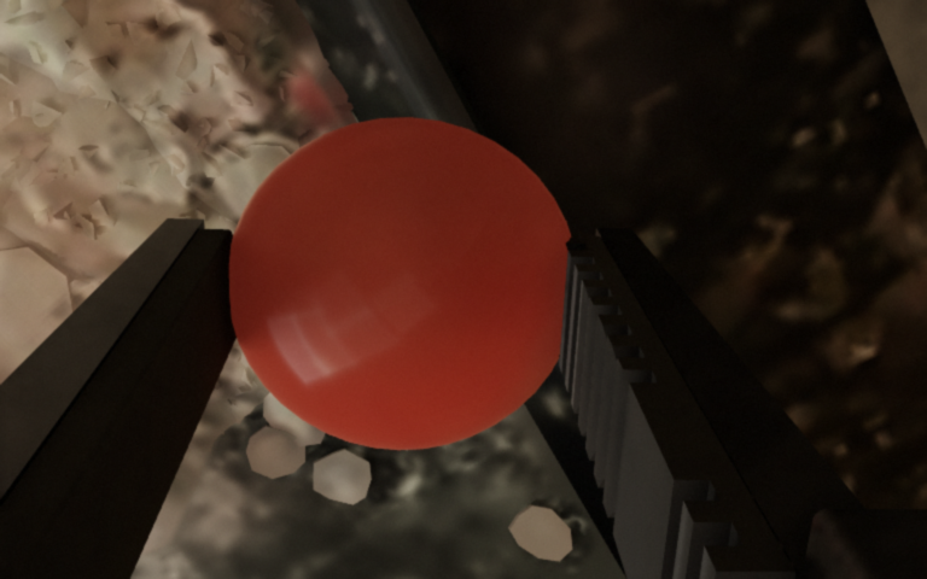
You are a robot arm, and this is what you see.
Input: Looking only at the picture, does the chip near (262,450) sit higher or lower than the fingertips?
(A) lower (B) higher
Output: (A) lower
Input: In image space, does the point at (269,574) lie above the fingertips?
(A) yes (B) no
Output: (B) no
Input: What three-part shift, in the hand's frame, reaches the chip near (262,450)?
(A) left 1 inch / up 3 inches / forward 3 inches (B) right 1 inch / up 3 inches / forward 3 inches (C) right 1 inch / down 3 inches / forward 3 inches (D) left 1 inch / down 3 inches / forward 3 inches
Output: (D) left 1 inch / down 3 inches / forward 3 inches
